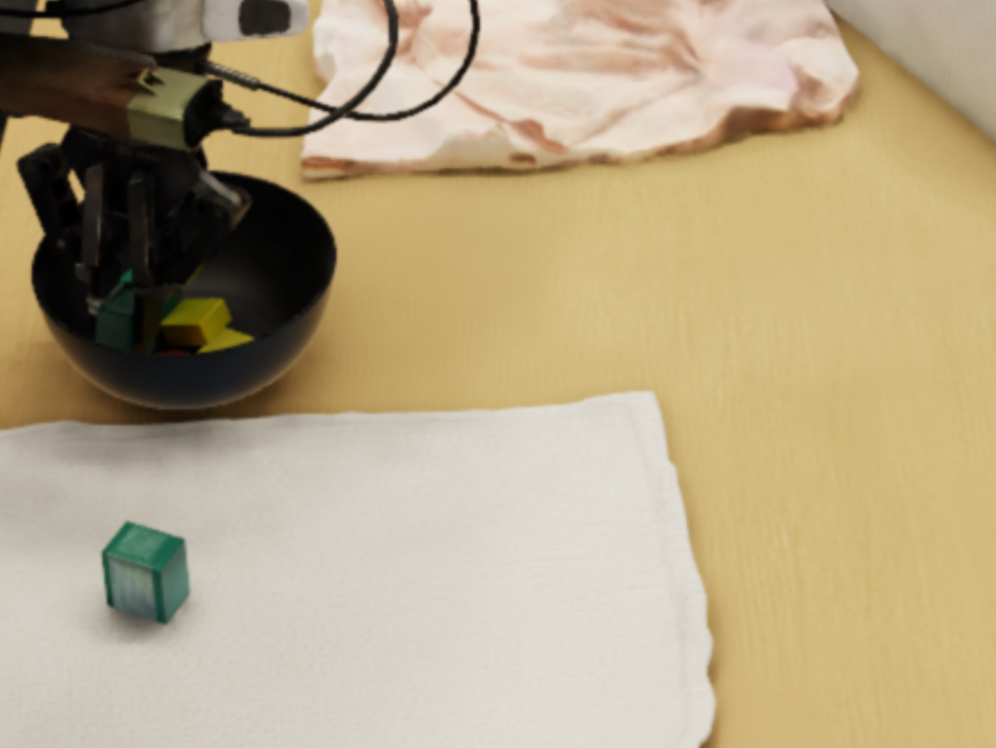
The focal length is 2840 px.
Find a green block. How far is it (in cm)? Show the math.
Position in the image: (162, 574)
Edge pixels: (102, 559), (188, 586)
Size in the image = √((188 - 102)² + (586 - 559)²) = 90 px
Physical size ≈ 4.8 cm
Depth = focal length · physical size / size in the image = 2840 · 4.8 / 90 = 151.5 cm
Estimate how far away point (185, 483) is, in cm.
155.2
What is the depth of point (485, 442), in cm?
158.4
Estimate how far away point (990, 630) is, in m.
1.475
